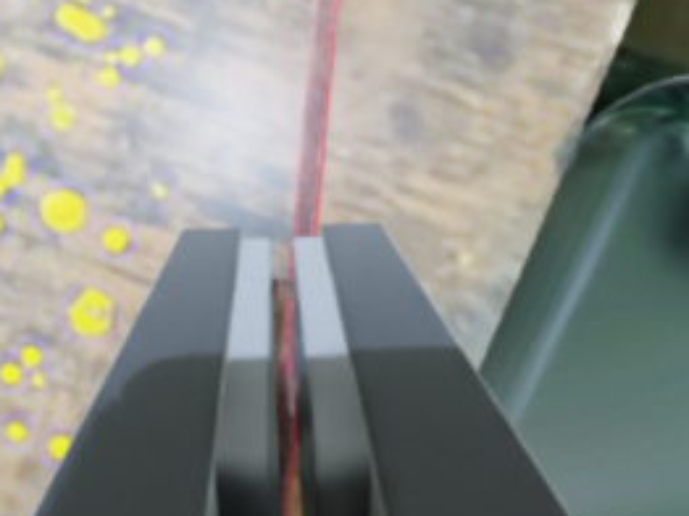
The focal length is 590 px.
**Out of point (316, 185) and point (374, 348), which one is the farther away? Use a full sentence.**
Of point (316, 185) and point (374, 348), the more distant from the viewpoint is point (316, 185).

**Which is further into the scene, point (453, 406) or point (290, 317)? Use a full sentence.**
Looking at point (453, 406) and point (290, 317), the one further back is point (290, 317).

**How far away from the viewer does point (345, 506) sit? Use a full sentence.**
Measured from the camera, point (345, 506) is 3.1 cm away.

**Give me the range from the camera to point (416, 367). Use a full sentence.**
The distance between the lens and point (416, 367) is 3.8 cm.

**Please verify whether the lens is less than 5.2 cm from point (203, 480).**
Yes.

